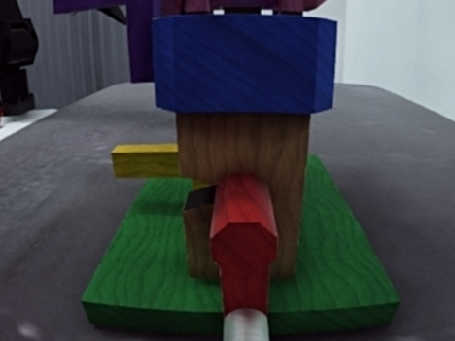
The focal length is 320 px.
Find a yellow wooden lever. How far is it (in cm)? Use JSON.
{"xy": [137, 158], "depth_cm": 17.1}
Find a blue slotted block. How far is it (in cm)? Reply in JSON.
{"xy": [264, 68], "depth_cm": 8.6}
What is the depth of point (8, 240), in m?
0.170
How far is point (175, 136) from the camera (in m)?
0.364
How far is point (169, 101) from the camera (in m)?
0.092
